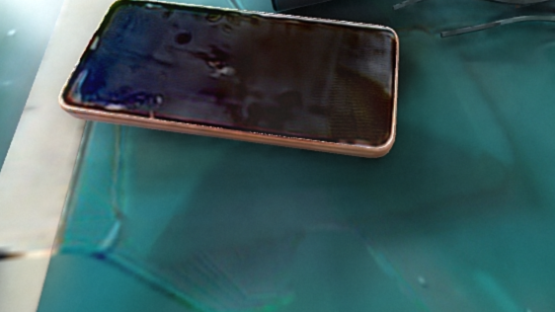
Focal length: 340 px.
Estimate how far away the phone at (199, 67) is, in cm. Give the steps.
Actual span ≈ 16.1 cm
Edges: (82, 52), (396, 94)
Apparent span = √((396 − 82)² + (94 − 52)²) = 317 px
Depth = focal length × actual span / apparent span = 340 × 16.1 / 317 = 17.3 cm
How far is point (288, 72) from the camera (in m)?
0.169
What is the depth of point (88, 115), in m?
0.158
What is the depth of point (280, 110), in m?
0.159
